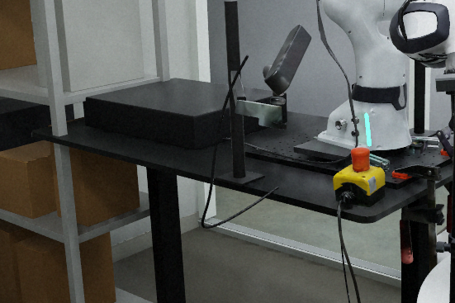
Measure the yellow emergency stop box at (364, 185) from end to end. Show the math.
Physical span ≈ 10.5 cm
Edge pixels: (332, 183), (384, 187)
Span in the image = sqrt((384 - 332)^2 + (187 - 183)^2) = 52 px
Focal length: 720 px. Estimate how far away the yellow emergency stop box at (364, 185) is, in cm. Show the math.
Depth = focal length * physical span / span in the image = 720 * 10.5 / 52 = 145.4 cm
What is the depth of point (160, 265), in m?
2.346
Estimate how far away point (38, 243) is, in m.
2.408
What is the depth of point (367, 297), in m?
2.820
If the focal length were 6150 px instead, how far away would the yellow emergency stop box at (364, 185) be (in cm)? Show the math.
Depth = focal length * physical span / span in the image = 6150 * 10.5 / 52 = 1241.8 cm
